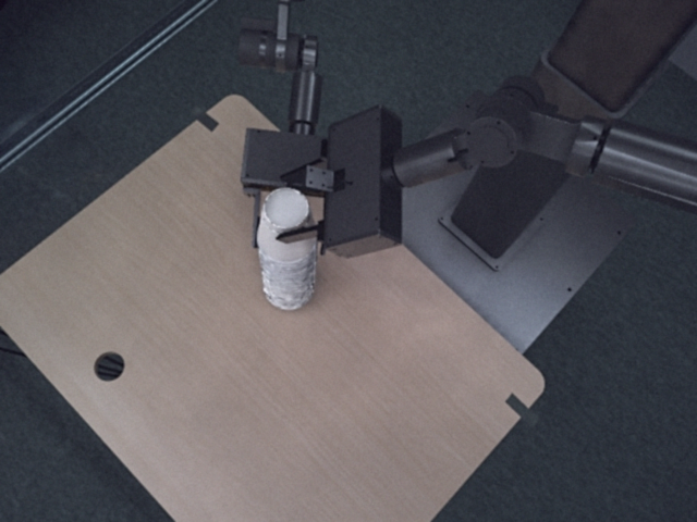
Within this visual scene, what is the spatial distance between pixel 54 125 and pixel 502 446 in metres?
1.614

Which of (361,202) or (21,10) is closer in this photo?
(361,202)

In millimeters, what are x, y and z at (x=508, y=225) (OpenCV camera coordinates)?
(332, -74, 1428)

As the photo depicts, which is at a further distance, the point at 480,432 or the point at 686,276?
the point at 686,276

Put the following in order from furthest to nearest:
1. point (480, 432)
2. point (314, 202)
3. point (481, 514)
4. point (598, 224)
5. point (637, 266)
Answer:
point (637, 266)
point (481, 514)
point (598, 224)
point (314, 202)
point (480, 432)

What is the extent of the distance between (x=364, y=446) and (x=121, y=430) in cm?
39.2

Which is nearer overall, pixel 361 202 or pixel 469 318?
pixel 361 202

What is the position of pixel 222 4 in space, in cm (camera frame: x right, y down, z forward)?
(-42.1, -85.7, 229.2)

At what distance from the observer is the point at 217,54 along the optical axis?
222.5cm

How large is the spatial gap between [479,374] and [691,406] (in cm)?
110.1

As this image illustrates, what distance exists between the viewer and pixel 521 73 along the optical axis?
2.288m

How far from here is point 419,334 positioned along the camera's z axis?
1188 millimetres

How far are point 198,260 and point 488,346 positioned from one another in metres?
0.527

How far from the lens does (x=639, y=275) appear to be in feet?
6.801

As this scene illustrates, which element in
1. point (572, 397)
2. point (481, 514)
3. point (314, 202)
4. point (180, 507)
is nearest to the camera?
point (180, 507)

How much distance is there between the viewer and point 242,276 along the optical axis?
1.197 m

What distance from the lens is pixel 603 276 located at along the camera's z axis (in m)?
2.063

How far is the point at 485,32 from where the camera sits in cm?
233.3

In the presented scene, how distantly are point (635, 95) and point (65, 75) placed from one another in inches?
69.84

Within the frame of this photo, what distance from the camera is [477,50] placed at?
2.306 metres

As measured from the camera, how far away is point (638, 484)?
1.866 m

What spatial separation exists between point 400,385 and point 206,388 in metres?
0.323

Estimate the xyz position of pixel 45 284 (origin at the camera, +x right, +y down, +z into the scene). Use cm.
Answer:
(-51.6, 4.0, 116.7)
